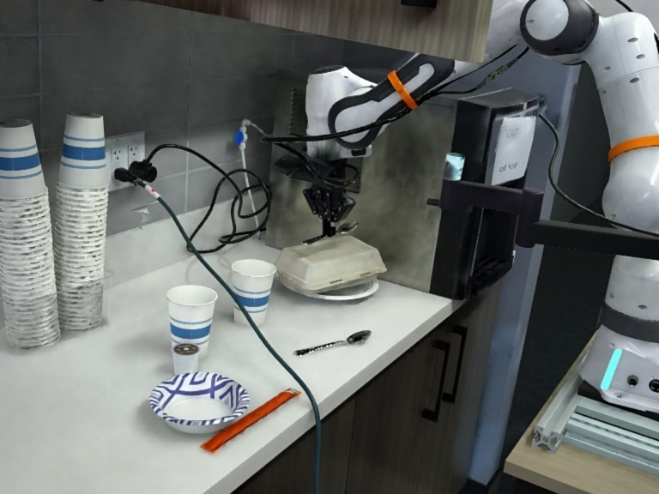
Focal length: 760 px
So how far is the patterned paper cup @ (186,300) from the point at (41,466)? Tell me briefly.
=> As the crow flies, the patterned paper cup @ (186,300) to the point at (41,466) is 0.42 m.
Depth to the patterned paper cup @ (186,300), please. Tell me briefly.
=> The depth of the patterned paper cup @ (186,300) is 1.38 m.
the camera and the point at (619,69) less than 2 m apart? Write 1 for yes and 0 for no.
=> 1
